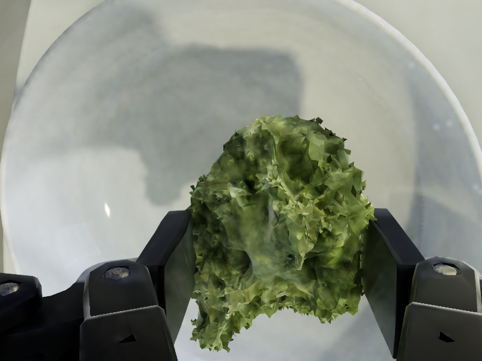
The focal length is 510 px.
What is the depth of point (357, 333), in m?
0.214
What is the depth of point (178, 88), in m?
0.220
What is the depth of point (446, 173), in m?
0.187
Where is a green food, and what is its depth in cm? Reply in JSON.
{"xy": [267, 236], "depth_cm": 12.5}
